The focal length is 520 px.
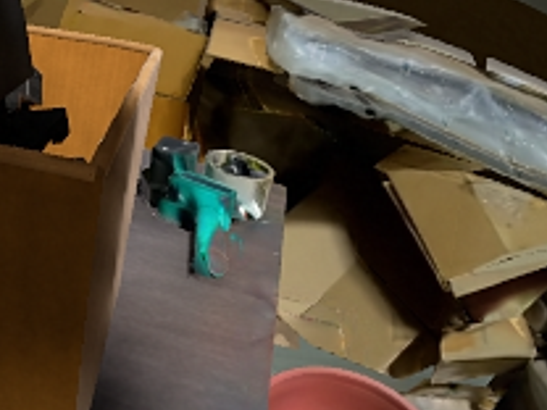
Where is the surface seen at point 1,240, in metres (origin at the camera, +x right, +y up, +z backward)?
(-0.103, -0.013, -0.179)

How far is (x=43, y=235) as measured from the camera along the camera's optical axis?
180 millimetres

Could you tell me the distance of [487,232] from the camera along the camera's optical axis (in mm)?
1195

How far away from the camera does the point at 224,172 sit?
61.8cm

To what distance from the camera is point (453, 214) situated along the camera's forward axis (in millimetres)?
1252

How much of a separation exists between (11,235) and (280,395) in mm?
487

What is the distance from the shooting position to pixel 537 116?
1.25 m

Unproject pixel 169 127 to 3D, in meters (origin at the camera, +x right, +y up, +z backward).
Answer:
(-0.297, 0.226, -1.483)

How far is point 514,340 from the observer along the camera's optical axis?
124.5cm

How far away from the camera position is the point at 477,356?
1.17 meters

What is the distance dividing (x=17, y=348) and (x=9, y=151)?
0.09m

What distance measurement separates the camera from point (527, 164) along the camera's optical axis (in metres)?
1.20

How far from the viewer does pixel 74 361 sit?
209mm

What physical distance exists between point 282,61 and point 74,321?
3.263 ft

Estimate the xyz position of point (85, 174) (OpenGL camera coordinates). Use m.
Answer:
(-0.064, 0.011, -0.170)

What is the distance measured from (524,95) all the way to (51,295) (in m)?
1.42

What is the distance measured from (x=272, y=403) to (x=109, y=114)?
1.286 ft

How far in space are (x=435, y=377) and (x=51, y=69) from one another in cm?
110.6
